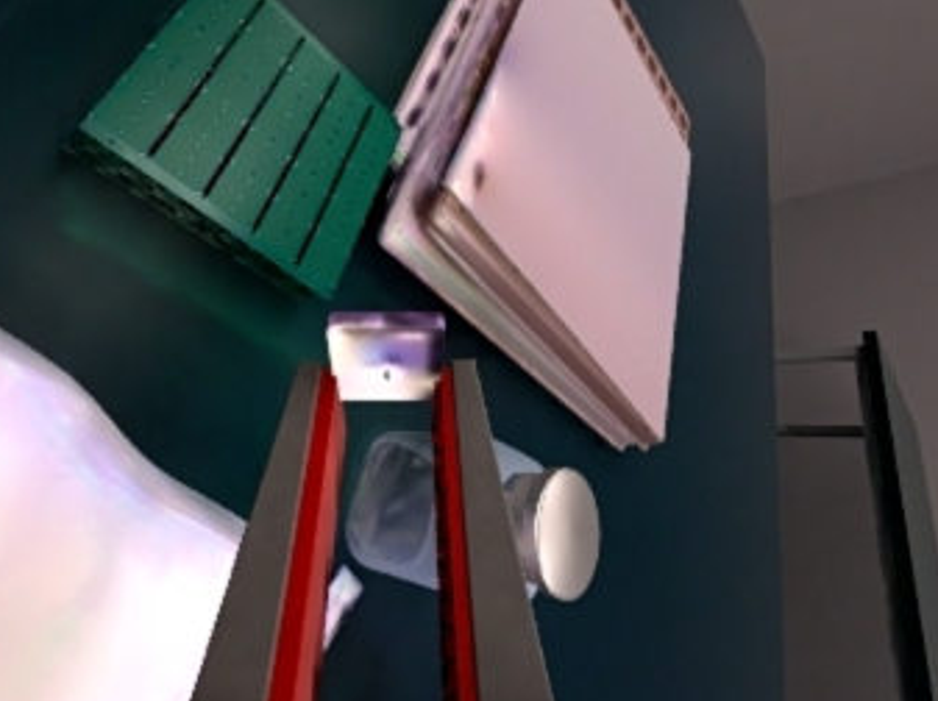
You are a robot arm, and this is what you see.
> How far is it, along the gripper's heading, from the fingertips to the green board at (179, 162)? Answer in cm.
12 cm
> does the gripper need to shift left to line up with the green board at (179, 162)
Yes
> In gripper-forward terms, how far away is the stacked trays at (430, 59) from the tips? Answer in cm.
33 cm
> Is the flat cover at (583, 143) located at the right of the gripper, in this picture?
Yes
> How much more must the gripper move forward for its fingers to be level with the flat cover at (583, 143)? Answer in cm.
34 cm
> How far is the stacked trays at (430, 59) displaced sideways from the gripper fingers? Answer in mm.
Right: 19 mm
